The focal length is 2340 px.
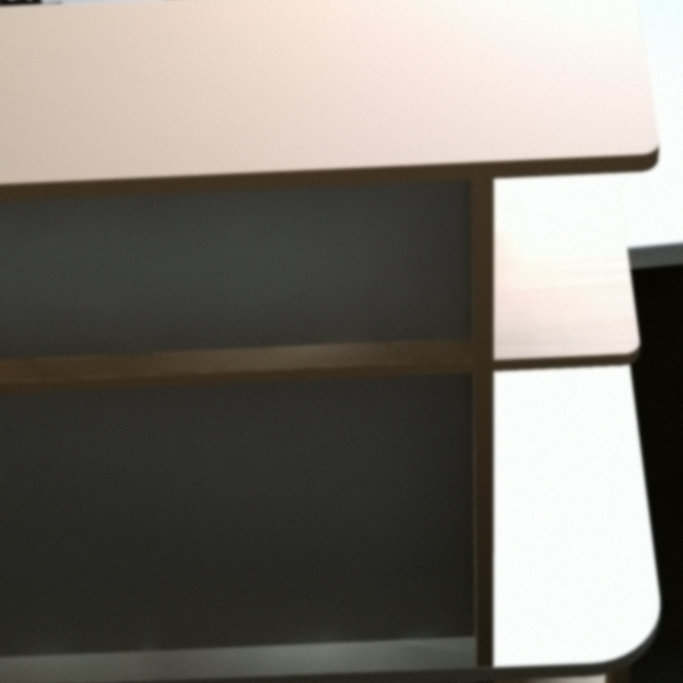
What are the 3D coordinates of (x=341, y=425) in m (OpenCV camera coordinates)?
(0.000, 0.044, 1.216)

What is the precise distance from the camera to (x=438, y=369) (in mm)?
1157

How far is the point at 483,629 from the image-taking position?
4.341 ft

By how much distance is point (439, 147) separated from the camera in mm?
1060

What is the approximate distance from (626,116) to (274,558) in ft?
1.203

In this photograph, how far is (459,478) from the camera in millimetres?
1251

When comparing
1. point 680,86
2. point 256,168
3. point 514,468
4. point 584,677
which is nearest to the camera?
point 256,168

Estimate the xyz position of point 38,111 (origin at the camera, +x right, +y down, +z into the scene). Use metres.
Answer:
(-0.141, -0.107, 1.089)

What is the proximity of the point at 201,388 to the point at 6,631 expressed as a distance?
24.8 centimetres

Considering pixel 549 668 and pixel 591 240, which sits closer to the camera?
pixel 591 240

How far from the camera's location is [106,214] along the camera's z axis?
43.10 inches

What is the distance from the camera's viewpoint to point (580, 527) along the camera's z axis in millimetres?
1416

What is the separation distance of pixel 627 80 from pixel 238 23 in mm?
190

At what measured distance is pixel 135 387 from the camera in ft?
3.817

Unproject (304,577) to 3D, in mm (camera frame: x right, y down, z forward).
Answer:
(-21, 133, 1318)

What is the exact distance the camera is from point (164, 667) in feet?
4.472

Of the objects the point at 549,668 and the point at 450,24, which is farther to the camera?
the point at 549,668

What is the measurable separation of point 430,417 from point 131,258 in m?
0.192

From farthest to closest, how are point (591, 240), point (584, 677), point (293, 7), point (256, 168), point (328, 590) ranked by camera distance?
point (584, 677)
point (328, 590)
point (591, 240)
point (293, 7)
point (256, 168)

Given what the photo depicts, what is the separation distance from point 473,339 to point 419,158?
129 mm

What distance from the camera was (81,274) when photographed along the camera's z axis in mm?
1125

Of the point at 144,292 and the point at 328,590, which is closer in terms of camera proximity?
the point at 144,292

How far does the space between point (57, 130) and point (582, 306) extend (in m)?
0.281
